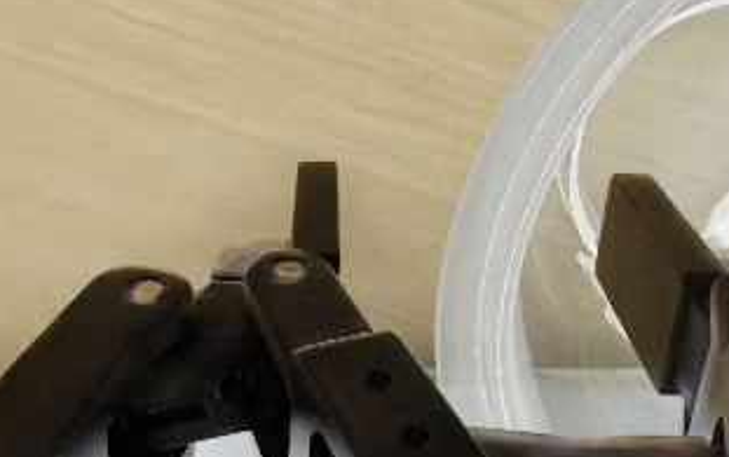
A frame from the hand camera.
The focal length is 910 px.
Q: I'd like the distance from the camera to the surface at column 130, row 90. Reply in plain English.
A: The surface at column 130, row 90 sits about 0.204 meters away.
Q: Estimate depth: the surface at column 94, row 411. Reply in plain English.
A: The depth is 0.099 meters.
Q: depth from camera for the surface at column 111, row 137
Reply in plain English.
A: The camera is 0.209 meters from the surface at column 111, row 137.
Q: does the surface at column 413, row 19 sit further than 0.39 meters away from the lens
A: no
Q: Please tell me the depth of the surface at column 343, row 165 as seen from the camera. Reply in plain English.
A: It's about 0.224 meters away.
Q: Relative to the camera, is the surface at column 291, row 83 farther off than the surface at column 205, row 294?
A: yes
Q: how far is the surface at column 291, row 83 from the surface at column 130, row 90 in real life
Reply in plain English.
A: Straight line: 0.037 meters.
